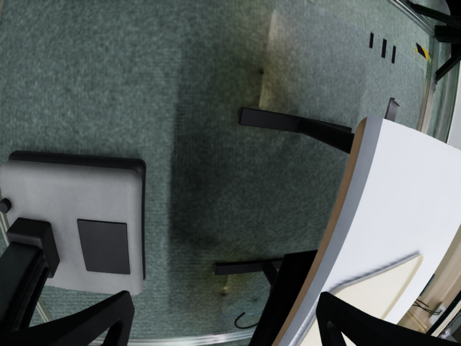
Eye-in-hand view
<question>Is the spot at pixel (x=384, y=185) on the left or right of the gripper as seen in the photo?</question>
<answer>right</answer>
<question>What's the forward offset of the spot at pixel (x=378, y=255) from the fingertips along the tool axis? I need it in metres. Leave out the unit.</question>
<answer>0.163</answer>
<question>Should the TCP slide left or right to align with the spot at pixel (x=422, y=139)?</question>
<answer>right</answer>
<question>vertical gripper-frame offset to the spot at pixel (x=384, y=185)? I need it in metres. Leave out the unit. Positive means up.</question>
<answer>+0.017</answer>
<question>Estimate the vertical offset, in the gripper's own frame, from the end-effector axis to the spot at pixel (x=422, y=139). I need it in metres. Leave out the unit. Use signs: + is up.</question>
<answer>+0.071</answer>
<question>Is the spot at pixel (x=378, y=255) on the gripper's right or left side?</question>
<answer>right</answer>
